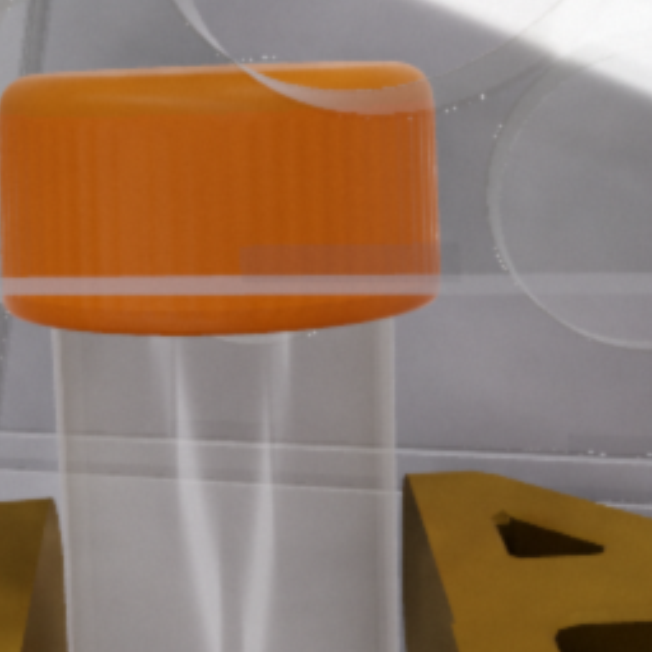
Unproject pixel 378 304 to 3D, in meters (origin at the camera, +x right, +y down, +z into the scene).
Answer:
(0.002, -0.001, 0.073)

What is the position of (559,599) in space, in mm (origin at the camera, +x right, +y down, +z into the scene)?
(10, 12, 78)

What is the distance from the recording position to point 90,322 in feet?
0.23

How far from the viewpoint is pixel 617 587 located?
0.08 metres

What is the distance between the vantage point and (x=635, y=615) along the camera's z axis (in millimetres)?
77

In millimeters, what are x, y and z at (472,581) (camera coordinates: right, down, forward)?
(7, 12, 80)

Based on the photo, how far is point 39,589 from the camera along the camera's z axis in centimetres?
8.4

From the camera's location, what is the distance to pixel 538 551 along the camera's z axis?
88mm

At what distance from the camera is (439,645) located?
84 millimetres

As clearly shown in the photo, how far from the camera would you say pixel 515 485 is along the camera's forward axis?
0.09 m

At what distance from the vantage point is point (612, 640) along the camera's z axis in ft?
0.25

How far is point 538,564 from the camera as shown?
82 mm
